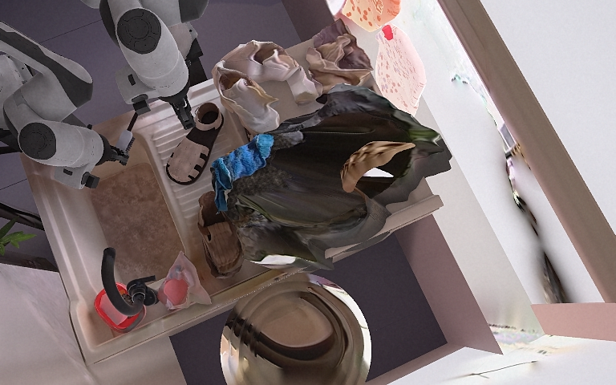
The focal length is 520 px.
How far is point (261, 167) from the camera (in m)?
1.185
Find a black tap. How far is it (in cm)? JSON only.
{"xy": [135, 289], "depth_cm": 128.4}
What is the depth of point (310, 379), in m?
1.364
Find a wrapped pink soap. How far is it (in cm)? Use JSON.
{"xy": [177, 280], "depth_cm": 132.4}
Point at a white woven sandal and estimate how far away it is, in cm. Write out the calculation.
Position in the image: (210, 120)
Edge pixels: (176, 182), (218, 107)
Size in the image = sqrt((218 - 176)**2 + (182 - 107)**2) = 86 px
Real size ~ 23.8 cm
Distance = focal length * real size / size in the image = 520 * 23.8 / 86 = 143.9 cm
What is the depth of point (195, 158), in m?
1.400
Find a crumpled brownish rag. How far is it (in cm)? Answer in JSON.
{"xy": [326, 79], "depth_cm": 145.6}
